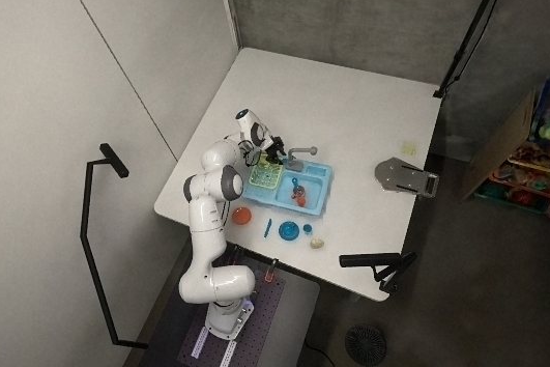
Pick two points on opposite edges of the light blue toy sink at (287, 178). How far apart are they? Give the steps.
Physical size: about 28.5 cm
Endpoints: (280, 207), (295, 148)
Size in pixels = sqrt((295 - 280)^2 + (207 - 148)^2) = 61 px
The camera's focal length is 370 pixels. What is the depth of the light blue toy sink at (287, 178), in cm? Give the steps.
Depth = focal length * physical size / size in pixels = 370 * 28.5 / 61 = 172.9 cm
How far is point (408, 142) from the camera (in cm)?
184.9
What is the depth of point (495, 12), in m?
1.529
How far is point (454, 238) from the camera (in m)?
2.220
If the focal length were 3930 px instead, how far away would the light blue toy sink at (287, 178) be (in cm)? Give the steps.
Depth = focal length * physical size / size in pixels = 3930 * 28.5 / 61 = 1836.1 cm
